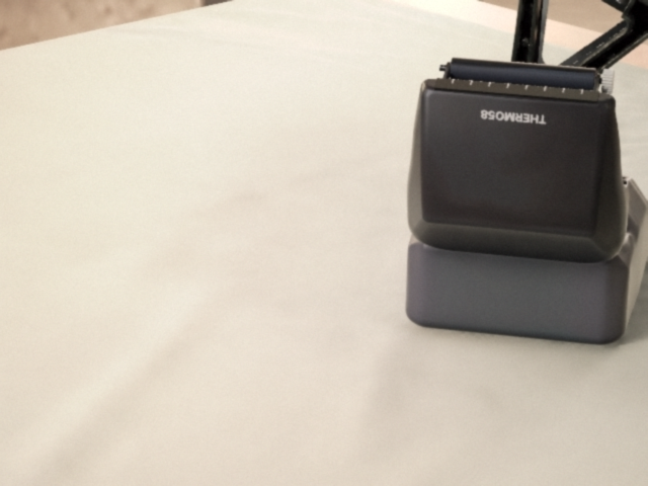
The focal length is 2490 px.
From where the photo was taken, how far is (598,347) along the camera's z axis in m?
0.976

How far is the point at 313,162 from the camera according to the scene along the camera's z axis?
1.186 meters

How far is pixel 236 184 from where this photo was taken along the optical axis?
3.781 ft

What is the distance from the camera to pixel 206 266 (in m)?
1.050

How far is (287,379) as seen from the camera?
939mm

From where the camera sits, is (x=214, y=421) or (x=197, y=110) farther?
(x=197, y=110)

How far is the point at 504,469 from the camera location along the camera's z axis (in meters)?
0.869

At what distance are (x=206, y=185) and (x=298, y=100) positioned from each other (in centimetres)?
14.5

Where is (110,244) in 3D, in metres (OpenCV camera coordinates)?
(-0.092, 0.001, 1.073)

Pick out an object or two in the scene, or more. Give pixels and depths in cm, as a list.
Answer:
- label printer [494,260]: 96.9 cm

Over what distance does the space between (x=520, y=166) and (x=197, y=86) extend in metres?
0.407

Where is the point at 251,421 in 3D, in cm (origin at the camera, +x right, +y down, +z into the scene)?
(-2.6, 6.5, 90.1)

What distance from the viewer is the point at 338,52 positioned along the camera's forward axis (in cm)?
136.6

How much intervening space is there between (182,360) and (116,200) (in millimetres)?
189

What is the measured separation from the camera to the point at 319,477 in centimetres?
85.9

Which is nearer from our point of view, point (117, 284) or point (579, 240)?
point (579, 240)

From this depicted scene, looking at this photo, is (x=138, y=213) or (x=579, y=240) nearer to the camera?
(x=579, y=240)

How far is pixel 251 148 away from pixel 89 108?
10.3 cm
